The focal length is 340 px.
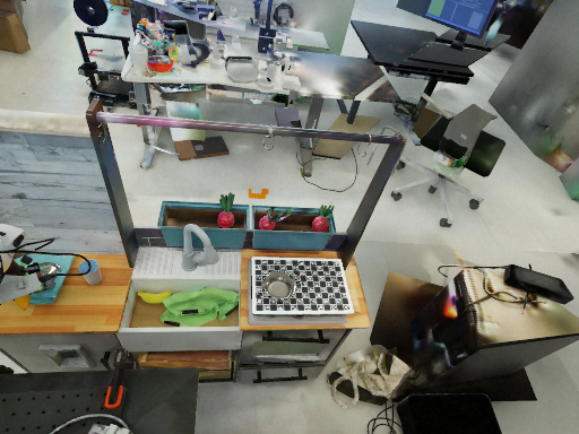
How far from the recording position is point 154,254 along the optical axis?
1072 mm

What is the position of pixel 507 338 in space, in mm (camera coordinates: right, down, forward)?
(759, 424, 1174)

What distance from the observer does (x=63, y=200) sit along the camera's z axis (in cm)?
87.1

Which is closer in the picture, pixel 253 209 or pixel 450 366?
pixel 253 209

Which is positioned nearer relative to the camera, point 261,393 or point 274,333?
point 274,333

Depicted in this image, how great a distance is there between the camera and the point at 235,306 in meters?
1.078

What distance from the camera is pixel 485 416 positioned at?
4.258 ft

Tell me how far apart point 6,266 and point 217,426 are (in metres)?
0.947

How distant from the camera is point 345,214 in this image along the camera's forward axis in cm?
214.3

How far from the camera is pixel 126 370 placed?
72.0cm

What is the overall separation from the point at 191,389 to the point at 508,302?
117.7 centimetres

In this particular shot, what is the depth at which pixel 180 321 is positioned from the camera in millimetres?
1022

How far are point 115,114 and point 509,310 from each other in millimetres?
1422

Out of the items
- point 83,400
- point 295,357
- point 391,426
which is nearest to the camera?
point 83,400

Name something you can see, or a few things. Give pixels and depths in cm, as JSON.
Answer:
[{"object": "red radish", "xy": [228, 222], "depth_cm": 100.8}, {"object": "office chair", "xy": [467, 144], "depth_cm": 179.9}, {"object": "green cloth", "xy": [199, 303], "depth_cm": 106.2}, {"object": "bag", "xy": [383, 366], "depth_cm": 148.7}, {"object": "steel pot", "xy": [279, 286], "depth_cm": 101.7}]

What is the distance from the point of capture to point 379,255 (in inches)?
77.10

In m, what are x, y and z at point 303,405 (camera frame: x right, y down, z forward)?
(0.058, 0.767, 1.372)

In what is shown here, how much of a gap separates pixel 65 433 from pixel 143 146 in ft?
6.389
